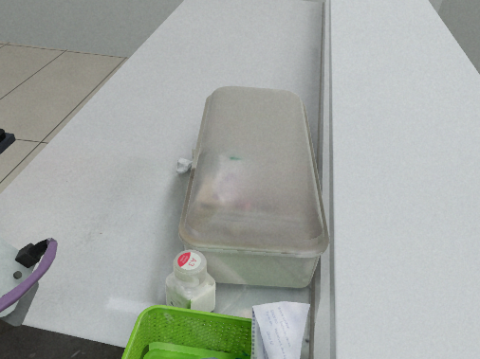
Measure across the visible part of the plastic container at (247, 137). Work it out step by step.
True size: about 14.7 cm
Edges: (187, 181), (320, 190)
Apparent size = sqrt((320 - 187)^2 + (190 - 181)^2) = 133 px
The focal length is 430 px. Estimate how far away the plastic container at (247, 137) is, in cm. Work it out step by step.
Distance = focal length * true size / apparent size = 430 * 14.7 / 133 = 47.5 cm
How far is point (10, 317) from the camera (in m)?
0.295
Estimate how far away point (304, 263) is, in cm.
42.9
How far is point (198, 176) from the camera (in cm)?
46.1
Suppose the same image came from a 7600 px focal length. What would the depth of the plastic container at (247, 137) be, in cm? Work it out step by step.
Distance = focal length * true size / apparent size = 7600 * 14.7 / 133 = 840.0 cm
